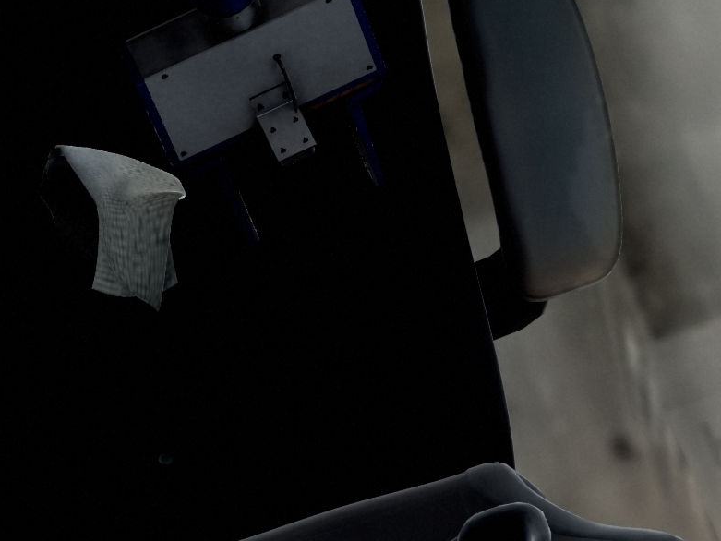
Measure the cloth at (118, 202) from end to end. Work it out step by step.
Physical size ≈ 8.7 cm
Edges: (95, 268), (134, 158)
Size in the image = √((134 − 95)² + (268 − 158)²) = 117 px
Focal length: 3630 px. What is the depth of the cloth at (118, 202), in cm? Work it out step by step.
Distance from the camera = focal length × physical size ÷ size in the image = 3630 × 8.7 ÷ 117 = 269.9 cm
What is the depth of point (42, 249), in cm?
264.9
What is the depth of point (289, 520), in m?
2.605
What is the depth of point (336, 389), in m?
2.624
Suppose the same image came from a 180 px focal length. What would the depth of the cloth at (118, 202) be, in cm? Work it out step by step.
Distance from the camera = focal length × physical size ÷ size in the image = 180 × 8.7 ÷ 117 = 13.4 cm
